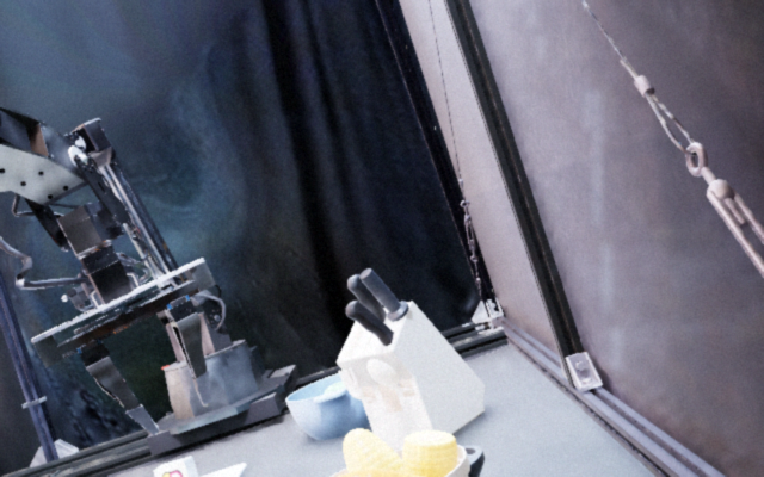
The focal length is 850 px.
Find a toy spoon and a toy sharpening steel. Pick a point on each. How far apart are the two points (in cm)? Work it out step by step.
Toy spoon: at (386, 373), depth ≈ 76.4 cm
Toy sharpening steel: at (392, 308), depth ≈ 79.3 cm
Offset in the image plane ≈ 5.7 cm
Depth offset = 79.3 − 76.4 = 2.9 cm
Distance = √(offset in the image plane² + depth offset²) = √(5.7² + 2.9²) = 6.4 cm
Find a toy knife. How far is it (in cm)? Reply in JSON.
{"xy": [381, 333], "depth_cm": 76.9}
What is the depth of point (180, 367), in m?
1.220
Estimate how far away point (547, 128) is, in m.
0.650
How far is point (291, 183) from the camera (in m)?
1.403
